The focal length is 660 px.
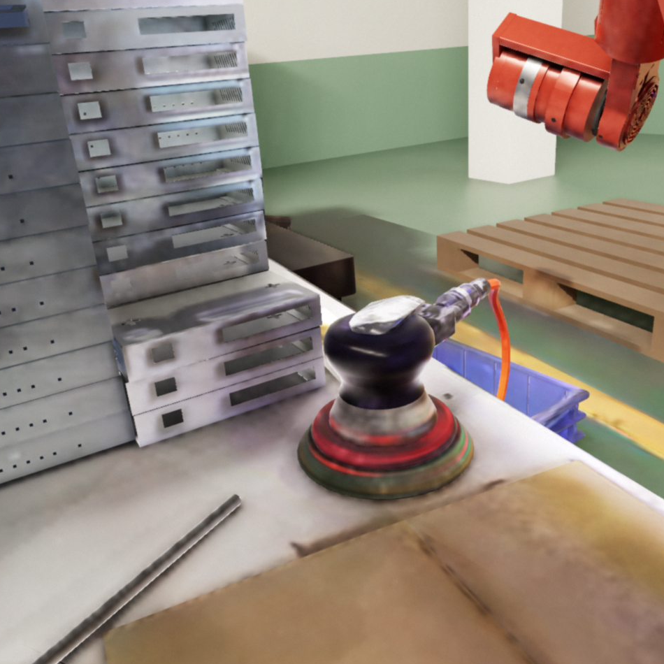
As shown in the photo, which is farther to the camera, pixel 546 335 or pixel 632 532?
pixel 546 335

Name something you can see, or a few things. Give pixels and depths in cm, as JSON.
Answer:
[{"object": "grey rod", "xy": [128, 588], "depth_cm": 34.9}]

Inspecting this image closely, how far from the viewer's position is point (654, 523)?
0.37 metres

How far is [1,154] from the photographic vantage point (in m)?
0.40

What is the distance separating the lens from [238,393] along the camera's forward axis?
1.874 ft

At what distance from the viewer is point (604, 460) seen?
139.8 centimetres

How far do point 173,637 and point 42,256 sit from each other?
25.5cm

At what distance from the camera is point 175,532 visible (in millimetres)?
405

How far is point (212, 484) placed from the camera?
1.472ft

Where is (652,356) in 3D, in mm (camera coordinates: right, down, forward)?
(881, 68, 1820)

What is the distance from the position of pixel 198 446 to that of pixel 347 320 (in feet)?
0.51

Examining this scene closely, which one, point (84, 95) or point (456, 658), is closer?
point (456, 658)

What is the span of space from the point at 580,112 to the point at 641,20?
108 millimetres

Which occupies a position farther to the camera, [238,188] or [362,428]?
[238,188]

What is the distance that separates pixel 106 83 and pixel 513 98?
0.33 m

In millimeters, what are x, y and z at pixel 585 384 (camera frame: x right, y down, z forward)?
(654, 136, 1709)

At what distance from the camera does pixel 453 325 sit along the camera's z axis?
0.48m

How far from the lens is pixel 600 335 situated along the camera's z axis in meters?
1.98
